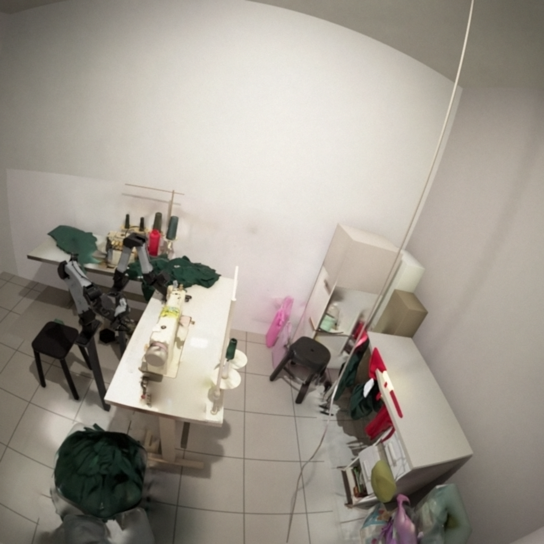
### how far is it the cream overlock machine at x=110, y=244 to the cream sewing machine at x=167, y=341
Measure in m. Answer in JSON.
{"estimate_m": 1.1}

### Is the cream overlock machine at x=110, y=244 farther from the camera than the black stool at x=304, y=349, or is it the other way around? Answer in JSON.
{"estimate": "black stool"}

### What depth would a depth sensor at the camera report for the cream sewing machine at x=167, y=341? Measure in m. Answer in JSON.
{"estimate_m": 1.2}

